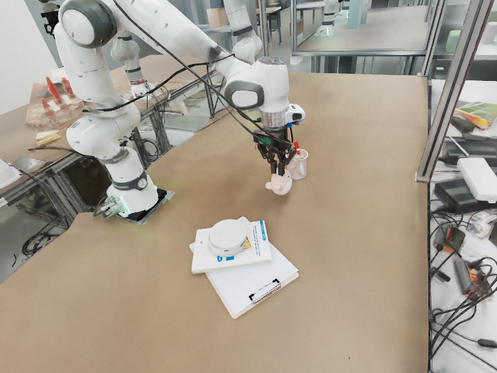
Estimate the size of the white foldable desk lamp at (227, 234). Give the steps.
Physical span ≈ 12.4 cm
Edge pixels: (227, 219), (227, 257)
Span in the image = 257 - 219 = 38 px
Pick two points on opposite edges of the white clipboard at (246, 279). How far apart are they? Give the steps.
Physical span ≈ 22.3 cm
Edge pixels: (219, 296), (284, 256)
Span in the image = sqrt((284 - 219)^2 + (296 - 256)^2) = 76 px
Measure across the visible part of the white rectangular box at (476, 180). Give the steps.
Physical span ≈ 10.2 cm
Edge pixels: (468, 185), (493, 172)
Span in the image = sqrt((493 - 468)^2 + (185 - 172)^2) = 28 px
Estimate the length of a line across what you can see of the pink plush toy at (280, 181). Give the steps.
Physical span ≈ 8.9 cm
Edge pixels: (274, 192), (287, 170)
Span in the image = sqrt((287 - 274)^2 + (192 - 170)^2) = 26 px
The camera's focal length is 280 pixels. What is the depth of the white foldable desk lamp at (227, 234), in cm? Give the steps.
Depth = focal length * physical span / span in the image = 280 * 12.4 / 38 = 91.4 cm
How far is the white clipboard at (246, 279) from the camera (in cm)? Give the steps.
Depth = focal length * physical span / span in the image = 280 * 22.3 / 76 = 82.2 cm
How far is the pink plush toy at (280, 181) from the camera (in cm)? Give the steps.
Depth = focal length * physical span / span in the image = 280 * 8.9 / 26 = 95.8 cm
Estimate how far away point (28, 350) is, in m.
0.714
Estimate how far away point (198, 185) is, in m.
1.191
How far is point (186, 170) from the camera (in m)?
1.294
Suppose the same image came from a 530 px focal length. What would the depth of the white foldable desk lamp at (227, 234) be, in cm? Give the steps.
Depth = focal length * physical span / span in the image = 530 * 12.4 / 38 = 172.9 cm
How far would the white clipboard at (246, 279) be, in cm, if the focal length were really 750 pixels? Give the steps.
Depth = focal length * physical span / span in the image = 750 * 22.3 / 76 = 220.1 cm
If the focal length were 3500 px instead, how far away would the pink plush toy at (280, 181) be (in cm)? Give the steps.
Depth = focal length * physical span / span in the image = 3500 * 8.9 / 26 = 1198.1 cm
